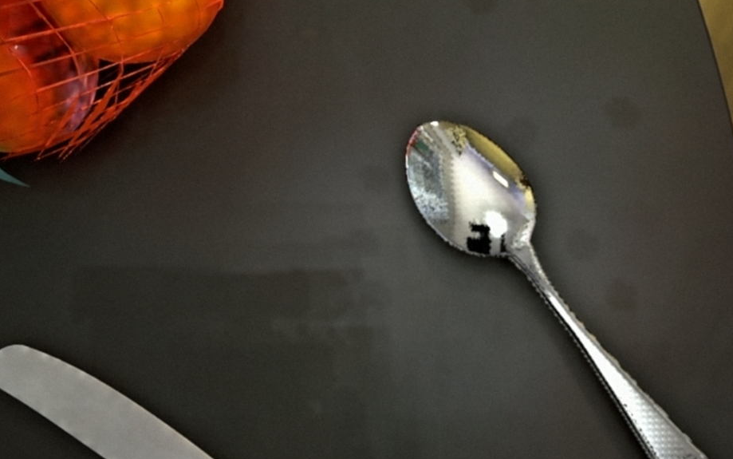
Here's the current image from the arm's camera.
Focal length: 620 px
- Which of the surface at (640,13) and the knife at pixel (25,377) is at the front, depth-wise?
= knife at pixel (25,377)
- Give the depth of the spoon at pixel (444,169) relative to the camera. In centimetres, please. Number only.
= 19.4
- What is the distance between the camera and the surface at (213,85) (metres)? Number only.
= 0.208
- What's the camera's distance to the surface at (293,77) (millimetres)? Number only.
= 208
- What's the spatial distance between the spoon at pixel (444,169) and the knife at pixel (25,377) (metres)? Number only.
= 0.139
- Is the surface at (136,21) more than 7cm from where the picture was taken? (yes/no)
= Yes
